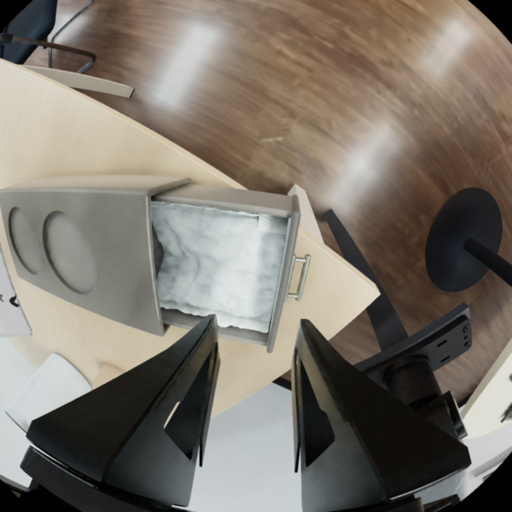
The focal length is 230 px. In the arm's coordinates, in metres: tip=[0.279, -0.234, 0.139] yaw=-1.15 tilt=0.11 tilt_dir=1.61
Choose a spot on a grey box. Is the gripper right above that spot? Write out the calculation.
Grey box: at (52, 228)
Spot straight below the gripper: (271, 256)
Gap right in the picture ≈ -0.192 m
Gap up in the picture ≈ 0.021 m
Picture right, in the arm's axes = (cos(yaw), sin(yaw)) = (cos(-1.15), sin(-1.15)) = (0.408, -0.913)
Picture up, in the arm's axes = (-sin(yaw), cos(yaw)) = (0.913, 0.408)
Move = gap right × picture right + gap up × picture up = -0.192 × (0.408, -0.913) + 0.021 × (0.913, 0.408) = (-0.059, 0.184) m
Goal = tip + move = (0.279, -0.234) + (-0.059, 0.184) = (0.220, -0.050) m
Length of the move = √((-0.059)² + 0.184²) = 0.193 m
Lined up (within 0.02 m)? 0.193 ≥ 0.02, so no
